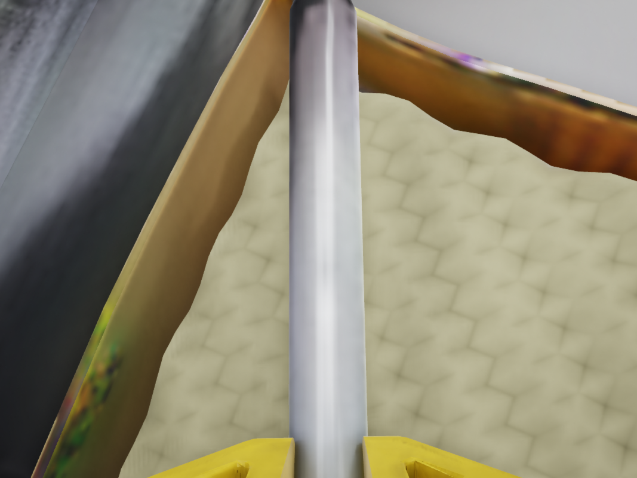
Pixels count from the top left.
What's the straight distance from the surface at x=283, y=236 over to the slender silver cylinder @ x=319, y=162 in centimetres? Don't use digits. Four centimetres.
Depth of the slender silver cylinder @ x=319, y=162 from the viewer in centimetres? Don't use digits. Ten centimetres.
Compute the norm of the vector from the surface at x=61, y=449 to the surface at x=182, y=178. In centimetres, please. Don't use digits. Five centimetres.
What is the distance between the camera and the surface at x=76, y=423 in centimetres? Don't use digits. Thirteen centimetres.
